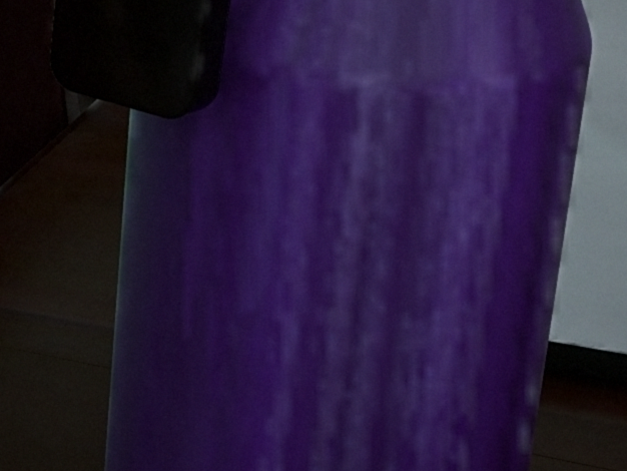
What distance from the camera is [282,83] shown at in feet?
0.979

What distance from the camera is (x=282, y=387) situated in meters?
0.314

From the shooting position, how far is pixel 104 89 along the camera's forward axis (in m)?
0.284

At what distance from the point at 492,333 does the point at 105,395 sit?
13.8 centimetres

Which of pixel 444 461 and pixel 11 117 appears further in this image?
pixel 11 117

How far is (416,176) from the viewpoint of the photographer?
0.991 ft

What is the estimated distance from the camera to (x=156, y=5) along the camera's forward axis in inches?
10.90

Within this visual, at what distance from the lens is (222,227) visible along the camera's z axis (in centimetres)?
30.9

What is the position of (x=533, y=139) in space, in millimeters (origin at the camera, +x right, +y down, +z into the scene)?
(30, -13, 310)

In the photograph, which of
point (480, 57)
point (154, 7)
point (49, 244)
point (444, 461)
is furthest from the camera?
point (49, 244)

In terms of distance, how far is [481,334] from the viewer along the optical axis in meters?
0.317

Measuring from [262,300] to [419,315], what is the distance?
2.2 centimetres

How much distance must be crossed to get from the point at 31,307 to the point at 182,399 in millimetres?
157

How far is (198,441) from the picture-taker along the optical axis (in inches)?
12.69

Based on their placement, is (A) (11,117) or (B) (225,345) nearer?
(B) (225,345)

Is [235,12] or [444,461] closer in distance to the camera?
[235,12]

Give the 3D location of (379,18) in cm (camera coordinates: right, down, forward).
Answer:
(0.9, -2.9, 29.7)

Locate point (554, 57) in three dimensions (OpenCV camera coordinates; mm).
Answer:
(33, -24, 309)

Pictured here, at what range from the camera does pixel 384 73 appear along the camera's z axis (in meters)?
0.296

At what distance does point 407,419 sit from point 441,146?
0.041 metres

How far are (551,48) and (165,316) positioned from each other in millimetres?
66

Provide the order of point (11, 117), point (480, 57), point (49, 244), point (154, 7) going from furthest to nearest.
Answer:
point (11, 117)
point (49, 244)
point (480, 57)
point (154, 7)
